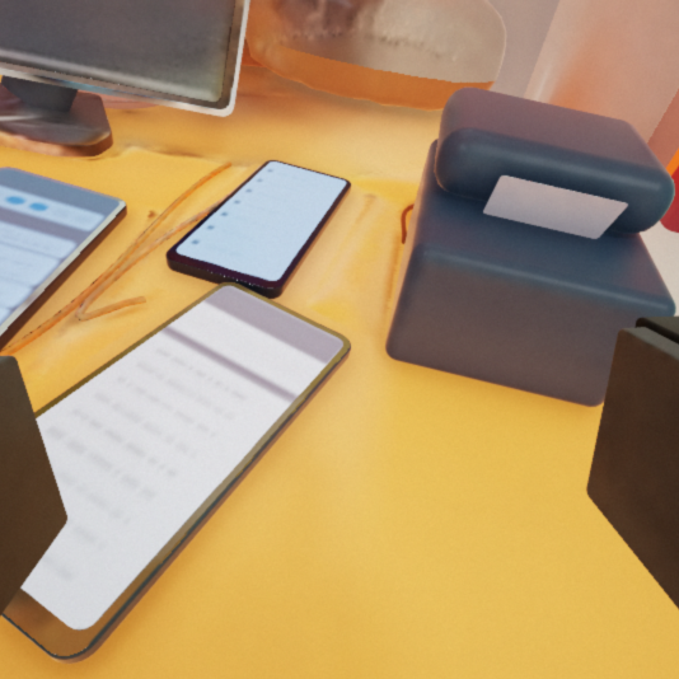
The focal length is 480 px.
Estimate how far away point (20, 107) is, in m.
0.395
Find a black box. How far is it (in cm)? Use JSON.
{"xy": [496, 200], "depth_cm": 22.9}
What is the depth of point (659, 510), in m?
0.056
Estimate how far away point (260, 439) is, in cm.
20.1
